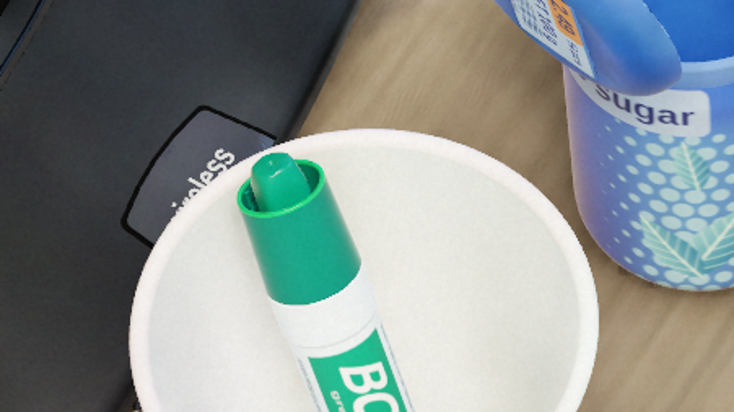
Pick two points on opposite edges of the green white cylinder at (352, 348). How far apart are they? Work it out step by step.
Physical size ≈ 1.8 cm
Edge pixels: (299, 368), (387, 336)
Size in pixels = √((387 - 299)² + (368 - 336)²) = 94 px
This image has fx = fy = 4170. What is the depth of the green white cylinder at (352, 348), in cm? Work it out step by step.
Depth = focal length × physical size / size in pixels = 4170 × 1.8 / 94 = 79.9 cm
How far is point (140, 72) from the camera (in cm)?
92.3
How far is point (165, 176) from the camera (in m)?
0.912
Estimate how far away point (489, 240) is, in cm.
82.0
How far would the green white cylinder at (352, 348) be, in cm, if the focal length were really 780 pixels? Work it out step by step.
Depth = focal length × physical size / size in pixels = 780 × 1.8 / 94 = 14.9 cm
